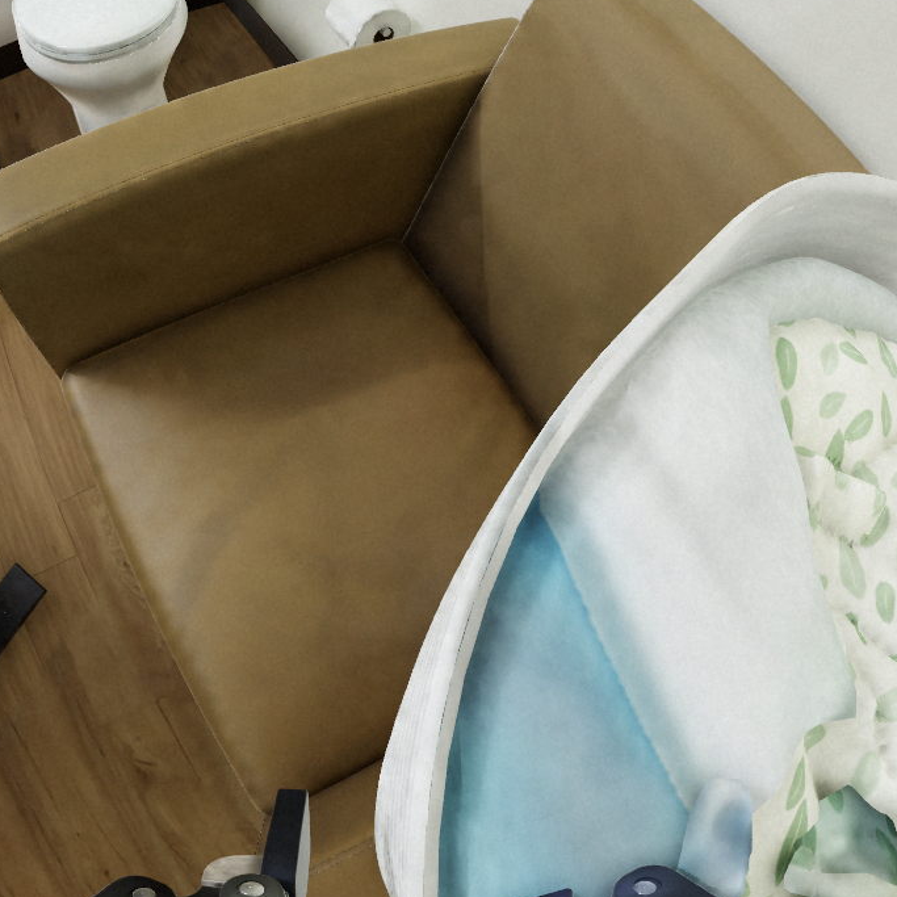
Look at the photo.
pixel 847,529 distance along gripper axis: 3.4 cm.
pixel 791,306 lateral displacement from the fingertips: 14.8 cm right.
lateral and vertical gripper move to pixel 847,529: 15.7 cm right / 6.1 cm up.
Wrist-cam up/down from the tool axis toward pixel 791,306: Up.
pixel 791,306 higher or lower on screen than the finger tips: Higher.
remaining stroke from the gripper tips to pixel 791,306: 5.3 cm.
